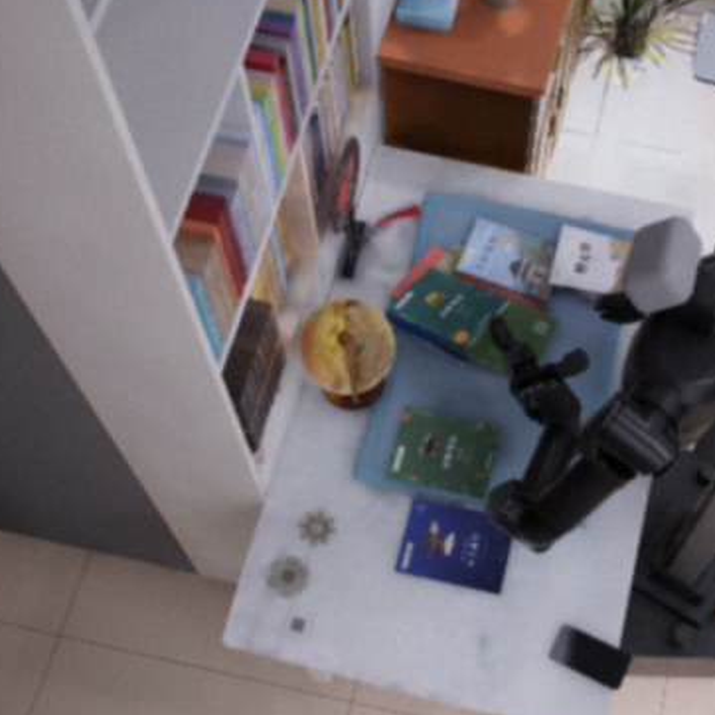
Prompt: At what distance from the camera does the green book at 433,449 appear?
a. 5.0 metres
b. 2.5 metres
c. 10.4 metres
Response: b

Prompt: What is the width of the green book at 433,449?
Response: 0.2 metres

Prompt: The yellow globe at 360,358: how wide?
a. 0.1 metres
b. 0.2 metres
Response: b

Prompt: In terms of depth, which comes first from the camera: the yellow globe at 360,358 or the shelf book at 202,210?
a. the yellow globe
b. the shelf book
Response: b

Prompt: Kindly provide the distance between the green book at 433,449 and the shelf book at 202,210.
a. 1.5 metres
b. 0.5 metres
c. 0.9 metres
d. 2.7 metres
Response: c

